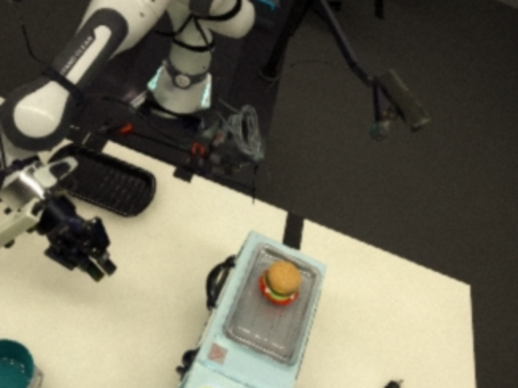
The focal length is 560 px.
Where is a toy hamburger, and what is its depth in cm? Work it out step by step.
Position in the image: (283, 288)
Edges: (266, 298), (297, 268)
Size in pixels = √((297 - 266)² + (298 - 268)²) = 43 px
True size ≈ 8.1 cm
Distance from the camera = focal length · true size / size in pixels = 560 · 8.1 / 43 = 105.5 cm
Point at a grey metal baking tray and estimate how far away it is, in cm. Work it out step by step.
Position in the image: (277, 325)
Edges: (238, 289), (309, 318)
Size in pixels = √((309 - 238)² + (318 - 289)²) = 77 px
True size ≈ 15.0 cm
Distance from the camera = focal length · true size / size in pixels = 560 · 15.0 / 77 = 109.1 cm
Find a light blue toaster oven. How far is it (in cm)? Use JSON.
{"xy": [228, 384], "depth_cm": 94.4}
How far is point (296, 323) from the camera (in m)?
1.079
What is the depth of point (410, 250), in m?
2.666
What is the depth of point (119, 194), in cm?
136.2
